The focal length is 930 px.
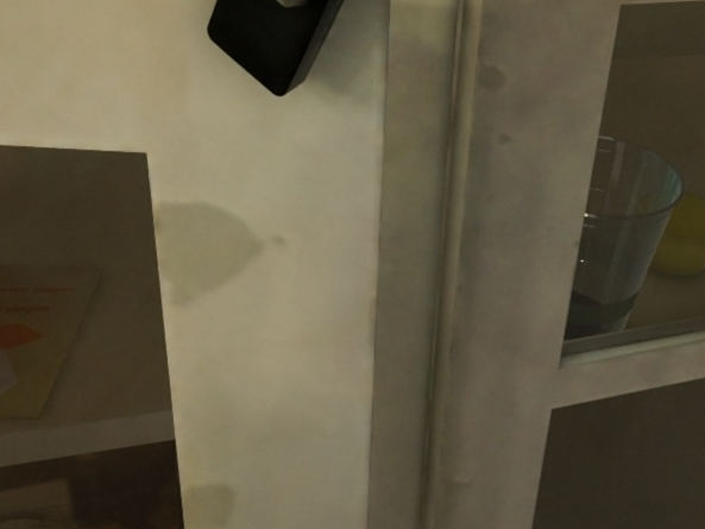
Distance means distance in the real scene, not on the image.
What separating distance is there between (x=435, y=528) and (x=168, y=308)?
0.28 meters

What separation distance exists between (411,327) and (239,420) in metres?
0.17

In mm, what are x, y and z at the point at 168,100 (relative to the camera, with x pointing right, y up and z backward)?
(-45, 40, -230)

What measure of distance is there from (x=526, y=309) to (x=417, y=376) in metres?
0.07

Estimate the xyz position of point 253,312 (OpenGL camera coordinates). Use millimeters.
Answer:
(-27, -13, -265)

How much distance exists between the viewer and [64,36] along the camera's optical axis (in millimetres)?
222

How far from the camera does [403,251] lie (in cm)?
41.8

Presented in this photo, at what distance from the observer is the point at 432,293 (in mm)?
435

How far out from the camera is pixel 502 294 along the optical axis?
41.6 centimetres

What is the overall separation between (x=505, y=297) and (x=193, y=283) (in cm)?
19.4

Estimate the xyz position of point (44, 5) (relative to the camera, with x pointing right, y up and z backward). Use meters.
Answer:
(-0.071, 0.060, -0.218)

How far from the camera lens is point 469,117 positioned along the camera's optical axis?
0.36m

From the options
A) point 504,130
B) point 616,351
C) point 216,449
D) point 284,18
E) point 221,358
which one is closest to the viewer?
point 284,18

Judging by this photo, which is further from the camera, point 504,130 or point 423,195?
point 423,195

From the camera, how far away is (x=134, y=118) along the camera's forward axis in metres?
0.23

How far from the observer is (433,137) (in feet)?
1.27

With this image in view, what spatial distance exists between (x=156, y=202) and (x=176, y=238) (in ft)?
0.04

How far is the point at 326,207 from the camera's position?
24.4cm

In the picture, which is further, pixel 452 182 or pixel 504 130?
pixel 452 182

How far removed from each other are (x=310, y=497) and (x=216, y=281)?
87 millimetres

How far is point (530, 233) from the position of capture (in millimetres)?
400

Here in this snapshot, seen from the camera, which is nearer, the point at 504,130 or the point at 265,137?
the point at 265,137

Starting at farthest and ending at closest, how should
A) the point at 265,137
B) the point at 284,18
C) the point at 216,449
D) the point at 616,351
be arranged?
the point at 616,351, the point at 216,449, the point at 265,137, the point at 284,18
